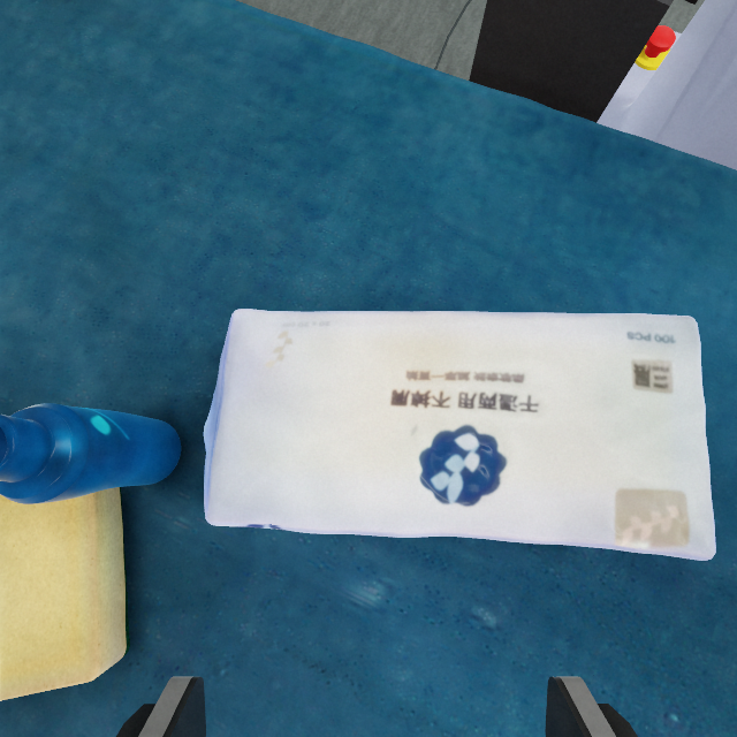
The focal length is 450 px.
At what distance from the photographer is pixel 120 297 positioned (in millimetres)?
299

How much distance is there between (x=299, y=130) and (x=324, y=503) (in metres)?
0.265

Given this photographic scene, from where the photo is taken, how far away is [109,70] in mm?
336

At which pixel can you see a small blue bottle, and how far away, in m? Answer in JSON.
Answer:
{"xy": [83, 453], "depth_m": 0.183}

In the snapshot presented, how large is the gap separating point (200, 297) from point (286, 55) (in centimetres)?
19.5

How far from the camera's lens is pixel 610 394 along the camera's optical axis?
186 mm

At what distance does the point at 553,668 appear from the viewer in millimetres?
247

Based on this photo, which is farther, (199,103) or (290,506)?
(199,103)

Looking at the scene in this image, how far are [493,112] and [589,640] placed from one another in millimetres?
341

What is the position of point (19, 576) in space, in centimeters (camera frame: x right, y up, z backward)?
(-18.3, -10.9, -23.5)

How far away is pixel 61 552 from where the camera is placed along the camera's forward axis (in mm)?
237

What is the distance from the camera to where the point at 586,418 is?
0.600 ft

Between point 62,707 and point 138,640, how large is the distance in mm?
52

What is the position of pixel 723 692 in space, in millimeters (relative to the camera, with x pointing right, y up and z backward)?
(191, -174, -242)

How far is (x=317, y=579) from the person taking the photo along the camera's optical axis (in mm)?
260

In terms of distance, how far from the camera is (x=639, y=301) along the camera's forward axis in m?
0.287

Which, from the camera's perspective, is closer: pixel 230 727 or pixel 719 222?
pixel 230 727

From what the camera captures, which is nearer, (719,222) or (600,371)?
(600,371)
